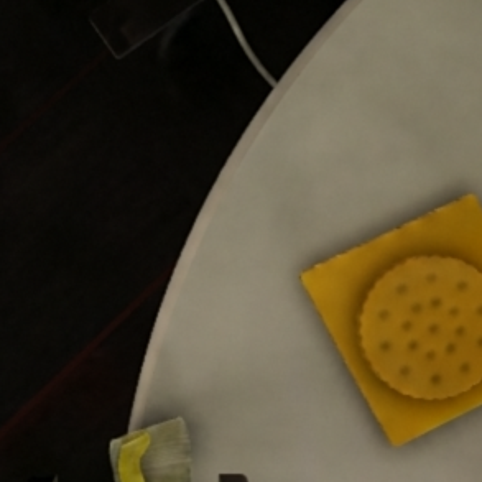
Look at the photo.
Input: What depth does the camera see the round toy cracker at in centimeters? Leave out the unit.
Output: 20.8
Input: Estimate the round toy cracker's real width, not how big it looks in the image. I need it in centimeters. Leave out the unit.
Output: 4.8
